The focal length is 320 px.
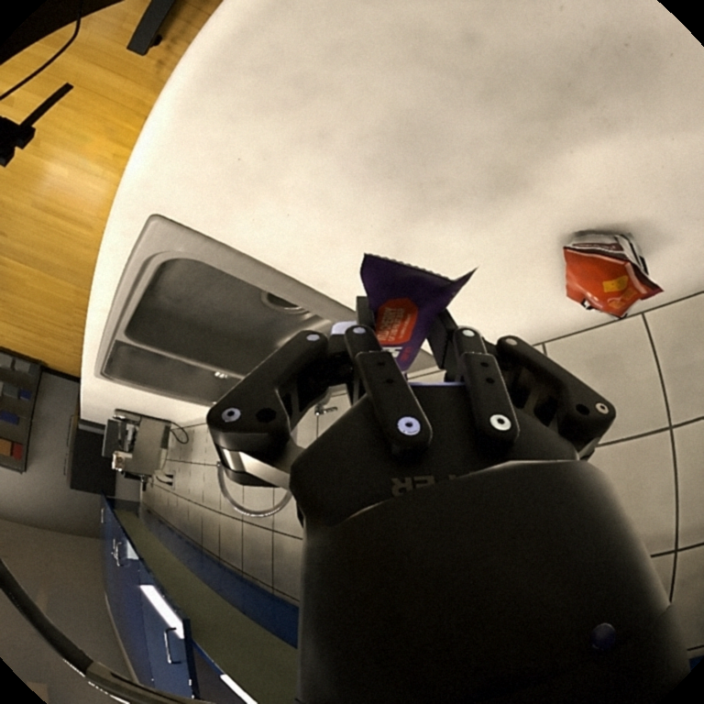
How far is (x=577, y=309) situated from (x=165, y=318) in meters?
0.771

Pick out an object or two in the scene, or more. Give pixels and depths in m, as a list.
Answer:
- faucet spout (225, 492): 0.746 m
- blue cupboard (131, 580): 0.775 m
- purple snack bar (412, 300): 0.143 m
- silver espresso machine (139, 461): 1.258 m
- orange snack bag (620, 270): 0.227 m
- blue cabinet door (178, 666): 0.413 m

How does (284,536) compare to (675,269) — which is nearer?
(675,269)

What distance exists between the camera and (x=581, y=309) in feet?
1.326

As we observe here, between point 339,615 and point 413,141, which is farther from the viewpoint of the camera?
point 413,141

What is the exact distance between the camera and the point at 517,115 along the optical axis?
0.530 ft

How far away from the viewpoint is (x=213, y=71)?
0.444 ft

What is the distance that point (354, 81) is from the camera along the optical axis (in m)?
0.153

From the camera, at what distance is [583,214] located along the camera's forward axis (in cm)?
23.7

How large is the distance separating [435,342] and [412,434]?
85mm

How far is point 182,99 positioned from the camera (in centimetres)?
15.0

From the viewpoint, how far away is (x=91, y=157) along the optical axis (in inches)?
33.70

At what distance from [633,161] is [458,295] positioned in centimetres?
26.7

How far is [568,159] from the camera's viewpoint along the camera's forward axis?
186 millimetres

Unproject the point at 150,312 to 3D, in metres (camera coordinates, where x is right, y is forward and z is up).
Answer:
(-0.424, 0.582, 0.084)

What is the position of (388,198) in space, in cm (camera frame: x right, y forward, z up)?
(3.1, 25.1, 13.1)

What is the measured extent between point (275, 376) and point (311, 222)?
8.74 inches

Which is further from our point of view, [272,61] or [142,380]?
[142,380]
